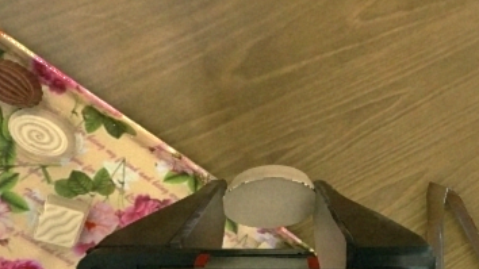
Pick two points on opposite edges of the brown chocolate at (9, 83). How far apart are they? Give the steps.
Real size ≈ 2.5 cm
Edge pixels: (1, 101), (19, 64)
Size in pixels = sqrt((19 - 1)^2 + (101 - 64)^2) = 41 px
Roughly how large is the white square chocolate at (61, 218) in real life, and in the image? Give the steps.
Real size ≈ 3.0 cm
Edge pixels: (52, 244), (70, 198)
Size in pixels = sqrt((70 - 52)^2 + (244 - 198)^2) = 49 px
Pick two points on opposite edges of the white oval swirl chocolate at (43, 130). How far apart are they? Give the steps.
Real size ≈ 2.7 cm
Edge pixels: (32, 152), (52, 113)
Size in pixels = sqrt((52 - 32)^2 + (152 - 113)^2) = 44 px
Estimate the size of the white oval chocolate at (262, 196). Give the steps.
Real size ≈ 3.8 cm
Edge pixels: (223, 196), (314, 196)
Size in pixels = 314 - 223 = 91 px
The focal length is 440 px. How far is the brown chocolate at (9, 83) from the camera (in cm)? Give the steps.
Depth = focal length * real size / size in pixels = 440 * 2.5 / 41 = 26.8 cm
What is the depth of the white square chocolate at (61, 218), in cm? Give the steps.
Depth = focal length * real size / size in pixels = 440 * 3.0 / 49 = 26.9 cm
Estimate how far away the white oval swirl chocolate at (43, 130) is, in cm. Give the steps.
Depth = focal length * real size / size in pixels = 440 * 2.7 / 44 = 27.0 cm
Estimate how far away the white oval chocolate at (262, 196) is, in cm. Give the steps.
Depth = focal length * real size / size in pixels = 440 * 3.8 / 91 = 18.4 cm
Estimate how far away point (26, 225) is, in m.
0.29
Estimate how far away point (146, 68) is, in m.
0.30
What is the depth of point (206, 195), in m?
0.17
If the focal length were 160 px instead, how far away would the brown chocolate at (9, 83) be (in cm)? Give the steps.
Depth = focal length * real size / size in pixels = 160 * 2.5 / 41 = 9.8 cm
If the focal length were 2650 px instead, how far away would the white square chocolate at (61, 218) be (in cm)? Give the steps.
Depth = focal length * real size / size in pixels = 2650 * 3.0 / 49 = 162.2 cm
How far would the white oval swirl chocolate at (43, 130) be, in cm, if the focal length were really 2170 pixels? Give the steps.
Depth = focal length * real size / size in pixels = 2170 * 2.7 / 44 = 133.2 cm
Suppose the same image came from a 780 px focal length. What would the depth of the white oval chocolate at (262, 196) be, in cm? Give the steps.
Depth = focal length * real size / size in pixels = 780 * 3.8 / 91 = 32.6 cm
